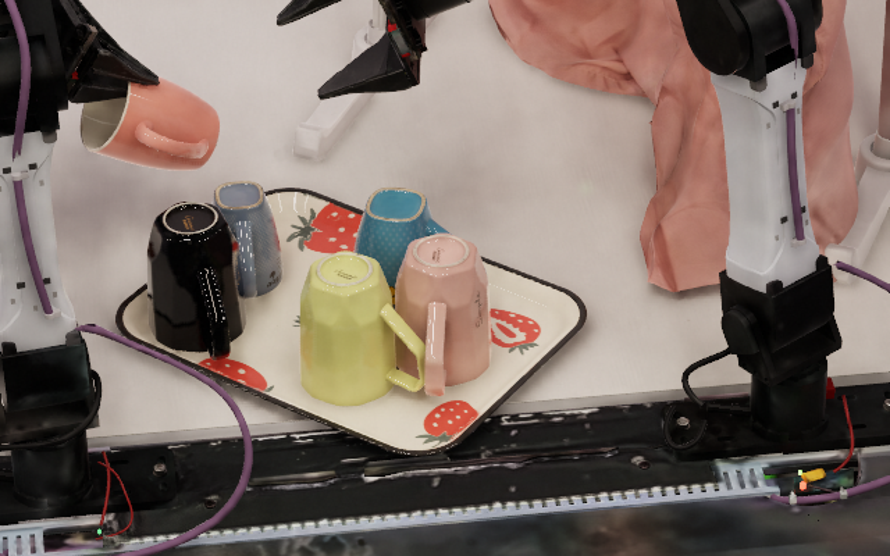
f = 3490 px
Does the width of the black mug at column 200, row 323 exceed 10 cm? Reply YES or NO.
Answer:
NO
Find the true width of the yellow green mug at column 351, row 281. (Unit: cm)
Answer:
Somewhere near 9 cm.
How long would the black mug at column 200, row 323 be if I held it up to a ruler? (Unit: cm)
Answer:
13 cm end to end.
